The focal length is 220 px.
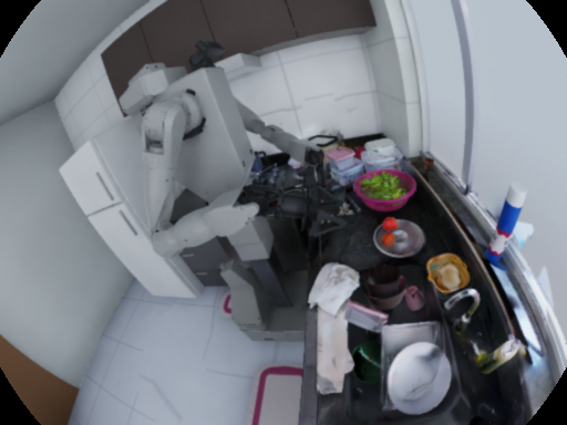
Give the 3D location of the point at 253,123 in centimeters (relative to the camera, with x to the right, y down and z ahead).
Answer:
(-16.4, -47.9, 112.3)

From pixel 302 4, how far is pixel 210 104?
815 mm

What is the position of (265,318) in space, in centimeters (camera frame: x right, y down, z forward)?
(-11.5, 66.7, 129.3)

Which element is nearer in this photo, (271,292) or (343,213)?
(343,213)

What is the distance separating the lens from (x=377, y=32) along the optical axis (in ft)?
2.838

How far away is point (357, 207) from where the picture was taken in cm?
102.7

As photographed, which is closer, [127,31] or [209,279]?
[127,31]

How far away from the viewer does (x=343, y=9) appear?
2.587ft

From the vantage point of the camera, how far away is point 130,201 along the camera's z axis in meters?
1.372

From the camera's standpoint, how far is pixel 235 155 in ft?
2.513

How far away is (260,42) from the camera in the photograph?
0.956 m

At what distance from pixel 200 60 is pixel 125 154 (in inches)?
46.51

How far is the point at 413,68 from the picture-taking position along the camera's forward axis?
0.768 meters

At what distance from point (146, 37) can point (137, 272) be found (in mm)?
2044

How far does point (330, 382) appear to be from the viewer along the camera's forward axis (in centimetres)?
46.3

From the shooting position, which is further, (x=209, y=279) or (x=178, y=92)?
(x=209, y=279)

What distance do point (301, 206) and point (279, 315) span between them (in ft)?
3.587
